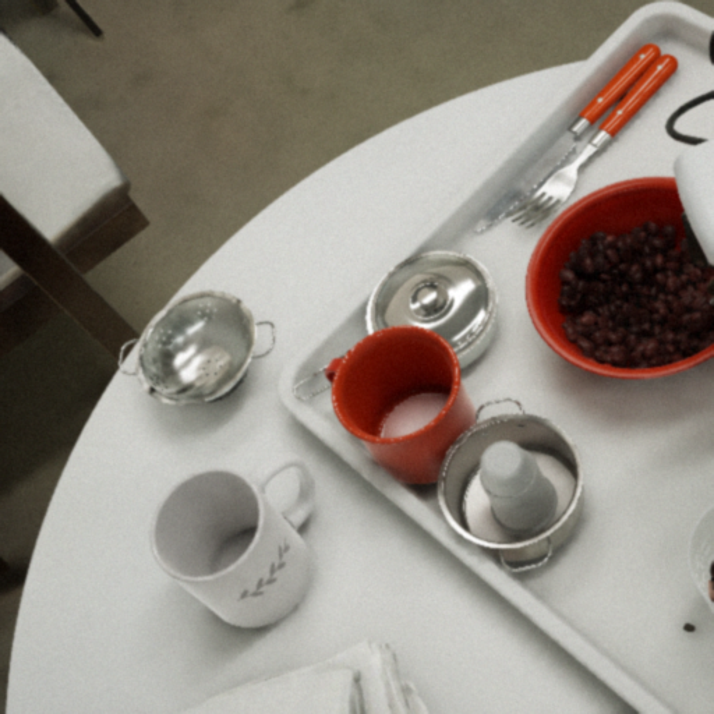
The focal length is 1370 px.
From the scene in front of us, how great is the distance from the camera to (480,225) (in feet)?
3.500

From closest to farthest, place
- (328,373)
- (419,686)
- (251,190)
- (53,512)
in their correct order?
(419,686) < (328,373) < (53,512) < (251,190)

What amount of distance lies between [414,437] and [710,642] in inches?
8.89

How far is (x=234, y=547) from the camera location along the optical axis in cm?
99.7

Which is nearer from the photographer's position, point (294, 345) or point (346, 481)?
point (346, 481)

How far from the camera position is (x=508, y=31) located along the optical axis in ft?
7.043

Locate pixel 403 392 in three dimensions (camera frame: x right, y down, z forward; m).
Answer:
(0.034, 0.026, 1.011)

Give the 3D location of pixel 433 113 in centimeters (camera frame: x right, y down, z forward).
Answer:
(6.4, -20.4, 115.1)

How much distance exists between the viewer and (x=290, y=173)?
7.042 ft

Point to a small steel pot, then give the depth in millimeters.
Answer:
(460, 484), 957 millimeters

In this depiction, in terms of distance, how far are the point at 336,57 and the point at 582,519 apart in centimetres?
145.5

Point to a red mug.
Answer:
[388, 370]

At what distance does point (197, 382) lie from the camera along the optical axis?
1079 millimetres

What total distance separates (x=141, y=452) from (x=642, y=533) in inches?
15.57

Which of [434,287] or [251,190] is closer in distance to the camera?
[434,287]

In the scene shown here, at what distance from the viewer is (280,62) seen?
2274 millimetres

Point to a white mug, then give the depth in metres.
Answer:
[243,572], 0.892 metres

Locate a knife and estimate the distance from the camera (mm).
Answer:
(537, 172), 1074 mm

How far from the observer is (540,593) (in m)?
0.906

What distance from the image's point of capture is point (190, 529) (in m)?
0.960

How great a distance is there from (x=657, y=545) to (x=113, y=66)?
5.728 feet

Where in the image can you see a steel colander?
(194,346)
